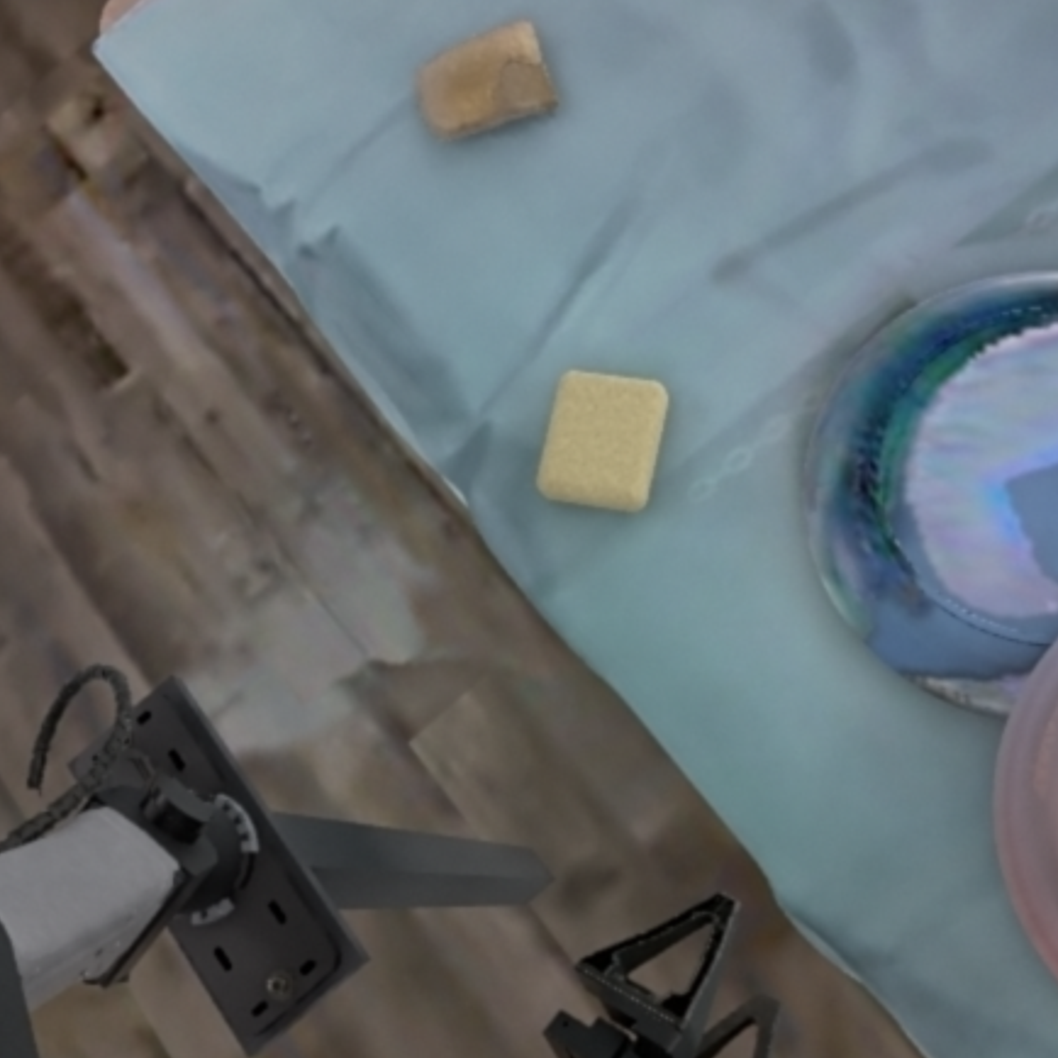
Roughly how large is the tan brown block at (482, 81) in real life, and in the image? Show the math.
Actual span ~ 8.5 cm
Opposite edges: (419, 103), (543, 62)
Span in the image = sqrt((543 - 419)**2 + (103 - 62)**2) = 131 px
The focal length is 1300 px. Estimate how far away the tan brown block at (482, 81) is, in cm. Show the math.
Depth = focal length * actual span / span in the image = 1300 * 8.5 / 131 = 84.4 cm
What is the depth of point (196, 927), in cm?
73.6
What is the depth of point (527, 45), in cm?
83.4
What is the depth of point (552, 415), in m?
0.757
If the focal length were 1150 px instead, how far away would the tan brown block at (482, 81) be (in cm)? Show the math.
Depth = focal length * actual span / span in the image = 1150 * 8.5 / 131 = 74.6 cm
